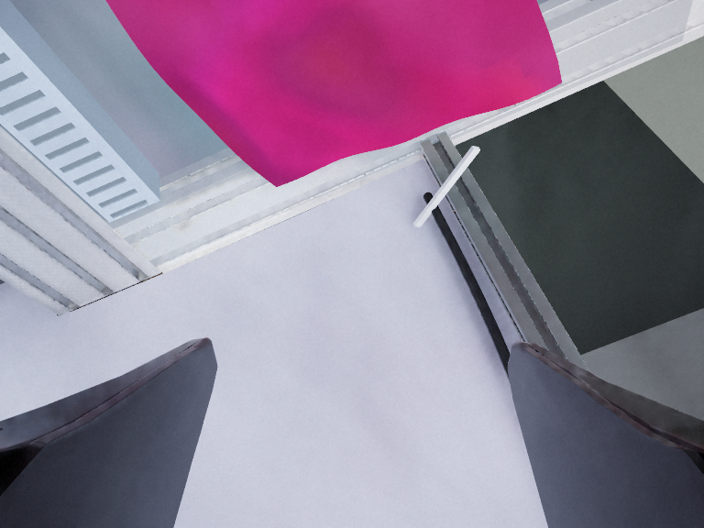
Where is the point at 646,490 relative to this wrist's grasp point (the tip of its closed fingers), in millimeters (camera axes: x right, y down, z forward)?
(44, 16, -61)

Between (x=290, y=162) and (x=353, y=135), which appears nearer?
(x=353, y=135)

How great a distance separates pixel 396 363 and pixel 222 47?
194mm

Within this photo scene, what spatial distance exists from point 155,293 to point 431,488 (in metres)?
0.245

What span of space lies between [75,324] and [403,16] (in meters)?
0.323

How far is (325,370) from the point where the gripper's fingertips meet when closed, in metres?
0.185

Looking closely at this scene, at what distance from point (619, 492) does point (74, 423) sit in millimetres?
92

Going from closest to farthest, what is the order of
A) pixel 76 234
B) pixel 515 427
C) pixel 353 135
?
pixel 515 427
pixel 353 135
pixel 76 234

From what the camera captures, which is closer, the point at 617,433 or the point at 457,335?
the point at 617,433

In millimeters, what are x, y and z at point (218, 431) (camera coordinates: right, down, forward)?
(-81, 102, 321)

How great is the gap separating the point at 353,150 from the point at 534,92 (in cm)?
10.3

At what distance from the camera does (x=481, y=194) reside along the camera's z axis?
1.086ft

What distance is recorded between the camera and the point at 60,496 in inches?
3.10

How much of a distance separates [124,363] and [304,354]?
136 millimetres

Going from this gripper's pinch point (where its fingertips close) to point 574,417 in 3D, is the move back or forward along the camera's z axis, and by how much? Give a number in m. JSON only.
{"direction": "back", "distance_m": 0.035}

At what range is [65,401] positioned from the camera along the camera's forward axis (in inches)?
3.75

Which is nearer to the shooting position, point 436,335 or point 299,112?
point 299,112

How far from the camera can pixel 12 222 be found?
338 mm

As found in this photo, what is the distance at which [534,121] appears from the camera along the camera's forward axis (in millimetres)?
1704

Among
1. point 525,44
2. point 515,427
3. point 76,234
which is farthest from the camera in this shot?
point 76,234

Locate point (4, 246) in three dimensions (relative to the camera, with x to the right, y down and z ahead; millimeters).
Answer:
(-226, -12, 342)

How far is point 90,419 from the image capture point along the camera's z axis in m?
0.087

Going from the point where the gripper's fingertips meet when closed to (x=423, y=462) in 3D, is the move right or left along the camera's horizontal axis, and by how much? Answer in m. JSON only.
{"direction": "right", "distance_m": 0.035}

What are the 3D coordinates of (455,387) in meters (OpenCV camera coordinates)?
(0.057, 0.068, 0.291)

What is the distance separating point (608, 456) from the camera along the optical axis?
0.310 ft

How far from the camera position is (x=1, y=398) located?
38.2 cm

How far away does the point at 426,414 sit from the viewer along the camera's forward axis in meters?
0.288
